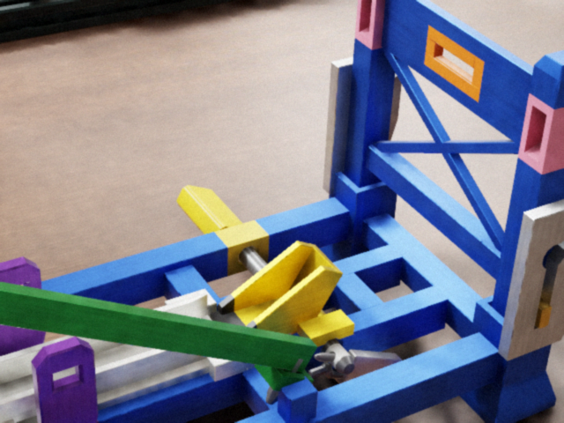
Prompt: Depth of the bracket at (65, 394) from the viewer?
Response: 14 inches

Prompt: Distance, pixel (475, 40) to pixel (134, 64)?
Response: 11 inches

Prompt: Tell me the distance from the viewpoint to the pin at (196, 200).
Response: 19 inches

